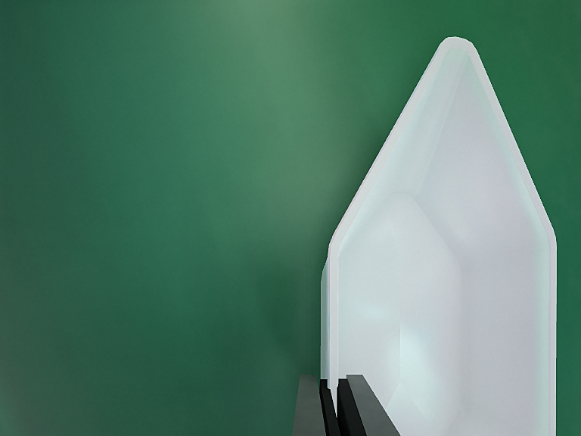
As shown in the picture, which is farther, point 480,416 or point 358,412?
point 480,416

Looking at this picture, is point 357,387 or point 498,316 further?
point 498,316

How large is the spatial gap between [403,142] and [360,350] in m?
0.062

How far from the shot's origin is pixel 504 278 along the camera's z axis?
168 millimetres

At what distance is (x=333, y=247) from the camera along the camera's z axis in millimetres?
122

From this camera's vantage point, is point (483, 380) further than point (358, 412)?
Yes

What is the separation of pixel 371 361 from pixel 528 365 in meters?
0.051

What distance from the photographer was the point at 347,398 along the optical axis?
0.377 ft

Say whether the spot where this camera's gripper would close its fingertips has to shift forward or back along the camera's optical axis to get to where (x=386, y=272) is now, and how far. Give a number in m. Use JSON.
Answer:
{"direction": "forward", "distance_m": 0.030}

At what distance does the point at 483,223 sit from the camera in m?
0.165

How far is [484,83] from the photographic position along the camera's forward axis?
5.74 inches

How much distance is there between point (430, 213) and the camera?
6.56 inches

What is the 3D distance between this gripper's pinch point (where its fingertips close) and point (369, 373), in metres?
0.030

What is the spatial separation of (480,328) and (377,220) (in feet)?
0.172

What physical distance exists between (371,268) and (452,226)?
32 mm

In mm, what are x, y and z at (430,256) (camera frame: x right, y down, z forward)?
(45, 12, 168)

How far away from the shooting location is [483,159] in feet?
0.508

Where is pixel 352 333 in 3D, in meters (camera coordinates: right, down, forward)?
(0.018, 0.034, 0.154)

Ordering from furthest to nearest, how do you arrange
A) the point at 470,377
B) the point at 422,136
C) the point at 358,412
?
the point at 470,377 > the point at 422,136 > the point at 358,412

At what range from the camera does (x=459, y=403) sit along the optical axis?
0.574 feet

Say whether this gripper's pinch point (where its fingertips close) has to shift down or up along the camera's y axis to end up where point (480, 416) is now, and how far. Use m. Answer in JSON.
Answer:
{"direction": "down", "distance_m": 0.020}

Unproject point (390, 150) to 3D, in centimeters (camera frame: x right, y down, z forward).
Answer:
(2.5, -1.7, 13.0)

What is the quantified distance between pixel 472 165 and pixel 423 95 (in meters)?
0.032

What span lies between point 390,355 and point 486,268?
0.142 ft

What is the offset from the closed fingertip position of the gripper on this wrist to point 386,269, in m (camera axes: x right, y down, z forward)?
(0.019, -0.030, 0.030)

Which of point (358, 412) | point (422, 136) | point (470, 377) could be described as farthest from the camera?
point (470, 377)

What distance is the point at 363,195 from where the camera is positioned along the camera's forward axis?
12.6 centimetres
